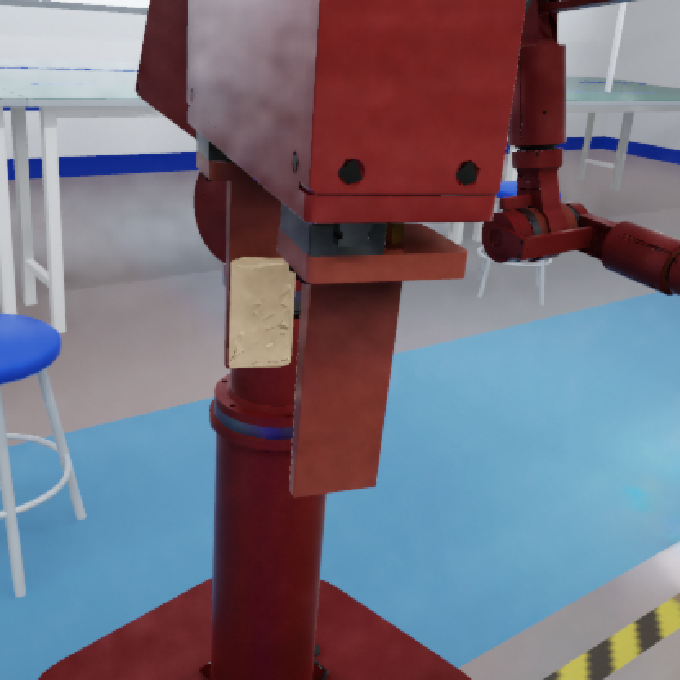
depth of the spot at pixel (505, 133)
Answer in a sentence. In camera coordinates, the spot at pixel (505, 133) has a depth of 167mm.
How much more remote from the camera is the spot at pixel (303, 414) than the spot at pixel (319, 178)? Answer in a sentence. Measured from the camera, the spot at pixel (303, 414) sits behind the spot at pixel (319, 178) by 49mm.
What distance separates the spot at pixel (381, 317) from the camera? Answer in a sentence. By my estimate, the spot at pixel (381, 317) is 202mm from the camera.
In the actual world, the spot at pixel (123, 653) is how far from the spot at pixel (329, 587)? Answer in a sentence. Measured point to point, the spot at pixel (123, 653) and the spot at pixel (329, 587) are 340mm apart.
